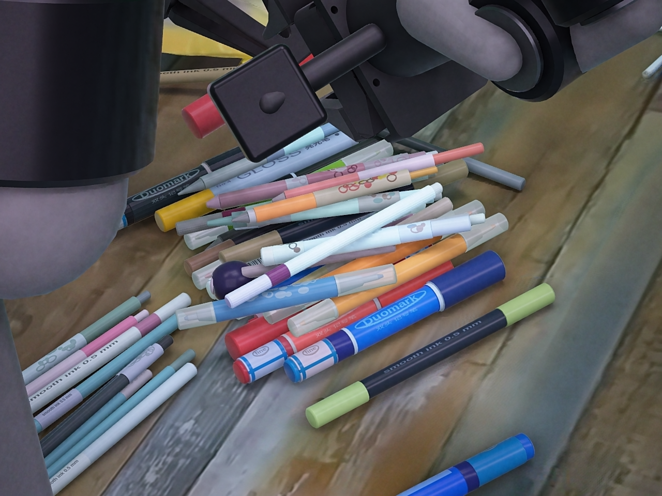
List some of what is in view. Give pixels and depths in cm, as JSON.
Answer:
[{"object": "blue marker", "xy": [375, 330], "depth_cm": 114.3}, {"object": "white pen", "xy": [373, 237], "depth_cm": 116.0}, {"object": "orange beige pen", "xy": [307, 199], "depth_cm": 119.6}, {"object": "black lime pen", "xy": [468, 332], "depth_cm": 113.7}, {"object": "red marker", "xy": [302, 322], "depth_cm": 113.2}]

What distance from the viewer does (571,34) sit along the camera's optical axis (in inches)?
33.46

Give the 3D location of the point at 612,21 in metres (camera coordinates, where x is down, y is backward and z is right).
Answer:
(-0.095, -0.829, 0.118)

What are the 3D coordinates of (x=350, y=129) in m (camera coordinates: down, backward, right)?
(-0.058, -0.974, 0.010)

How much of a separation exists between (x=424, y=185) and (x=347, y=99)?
0.271m

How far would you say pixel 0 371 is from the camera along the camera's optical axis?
0.819 metres

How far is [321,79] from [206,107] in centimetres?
19.6

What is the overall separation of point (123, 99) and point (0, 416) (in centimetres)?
23.8

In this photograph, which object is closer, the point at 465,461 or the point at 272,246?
the point at 465,461

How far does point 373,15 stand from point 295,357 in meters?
0.267

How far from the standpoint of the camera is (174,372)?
1144 mm

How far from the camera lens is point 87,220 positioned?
643mm

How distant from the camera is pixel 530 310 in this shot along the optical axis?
3.786 ft

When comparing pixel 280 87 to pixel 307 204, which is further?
pixel 307 204

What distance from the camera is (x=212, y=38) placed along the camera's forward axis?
3.719ft

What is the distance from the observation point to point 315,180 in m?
1.246

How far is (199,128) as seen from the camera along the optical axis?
1095mm

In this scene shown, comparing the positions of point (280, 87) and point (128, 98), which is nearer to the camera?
point (128, 98)
